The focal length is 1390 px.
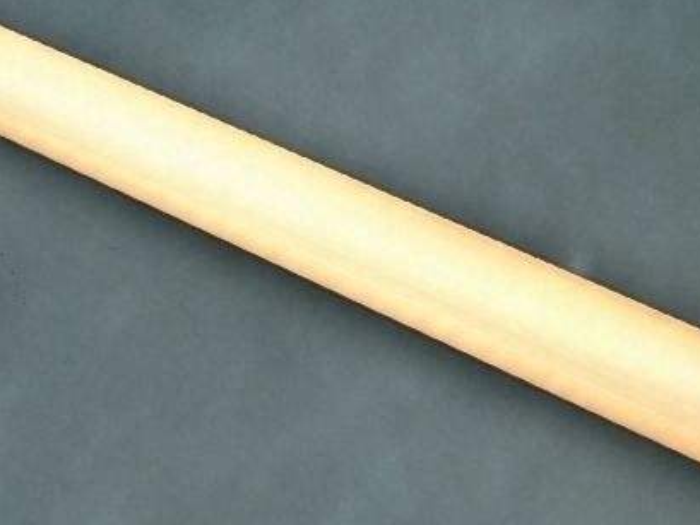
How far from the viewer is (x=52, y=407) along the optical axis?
0.206 m

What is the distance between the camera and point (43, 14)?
0.231 metres

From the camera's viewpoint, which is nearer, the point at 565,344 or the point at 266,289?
the point at 565,344

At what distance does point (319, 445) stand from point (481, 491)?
2.4 centimetres

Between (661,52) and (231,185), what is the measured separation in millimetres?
63

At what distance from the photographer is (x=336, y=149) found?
0.678 feet

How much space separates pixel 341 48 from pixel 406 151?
21 millimetres

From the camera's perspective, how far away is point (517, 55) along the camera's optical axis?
203 millimetres

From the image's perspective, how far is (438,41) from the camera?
20.8 cm

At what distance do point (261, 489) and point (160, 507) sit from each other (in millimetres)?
15

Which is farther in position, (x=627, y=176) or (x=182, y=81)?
(x=182, y=81)

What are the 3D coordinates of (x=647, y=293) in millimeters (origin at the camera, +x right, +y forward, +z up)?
(40, 185, -4)

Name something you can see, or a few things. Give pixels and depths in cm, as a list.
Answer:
- drumstick [533,334]: 17.2 cm

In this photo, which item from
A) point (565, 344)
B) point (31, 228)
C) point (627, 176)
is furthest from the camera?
point (31, 228)

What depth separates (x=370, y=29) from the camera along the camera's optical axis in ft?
0.695

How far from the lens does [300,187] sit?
189 millimetres

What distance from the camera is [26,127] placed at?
0.208 meters

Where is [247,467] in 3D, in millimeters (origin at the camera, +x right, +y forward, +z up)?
(-14, 194, -29)
